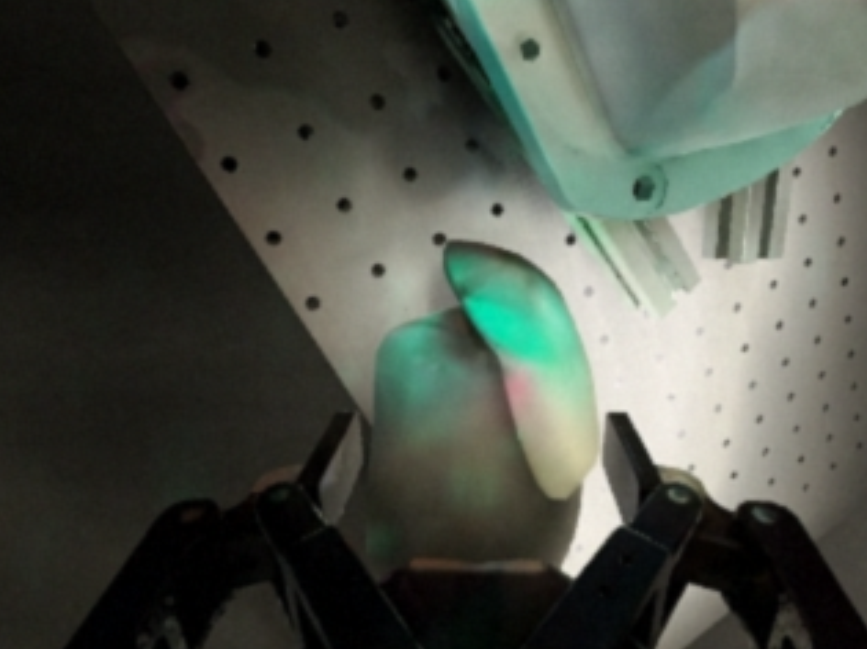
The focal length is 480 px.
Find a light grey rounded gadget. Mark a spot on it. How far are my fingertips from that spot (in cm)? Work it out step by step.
Where the fingertips would meet: pixel (482, 419), depth ~ 17.7 cm
Light grey rounded gadget: pixel (505, 416), depth ~ 12.8 cm
Forward = object depth - fingertip depth = 12.8 - 17.7 = -4.9 cm
Right of the fingertips ~ 0.7 cm
Down from the fingertips ~ -1.1 cm
Straight-line distance = sqrt(forward**2 + right**2 + down**2) = sqrt((-4.9)**2 + 0.7**2 + (-1.1)**2) = 5.1 cm
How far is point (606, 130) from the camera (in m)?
0.142
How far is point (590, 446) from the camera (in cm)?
12.5
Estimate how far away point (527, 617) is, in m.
0.091
